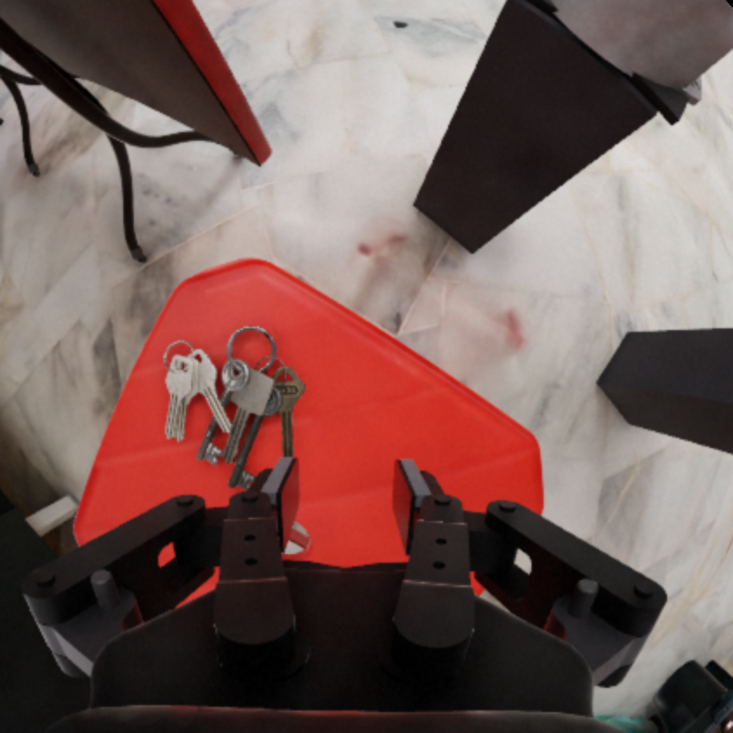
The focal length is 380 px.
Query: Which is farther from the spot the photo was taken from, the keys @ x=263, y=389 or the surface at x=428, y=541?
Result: The keys @ x=263, y=389.
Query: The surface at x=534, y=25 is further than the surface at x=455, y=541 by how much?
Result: 0.114 m.
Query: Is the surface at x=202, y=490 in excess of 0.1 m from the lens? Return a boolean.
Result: True
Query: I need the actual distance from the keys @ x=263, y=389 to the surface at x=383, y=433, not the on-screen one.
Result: 0.071 m.
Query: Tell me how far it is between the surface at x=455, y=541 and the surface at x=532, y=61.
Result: 0.350 m.
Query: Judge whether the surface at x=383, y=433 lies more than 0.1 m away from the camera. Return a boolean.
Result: True
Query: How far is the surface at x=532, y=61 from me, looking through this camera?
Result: 0.223 m.
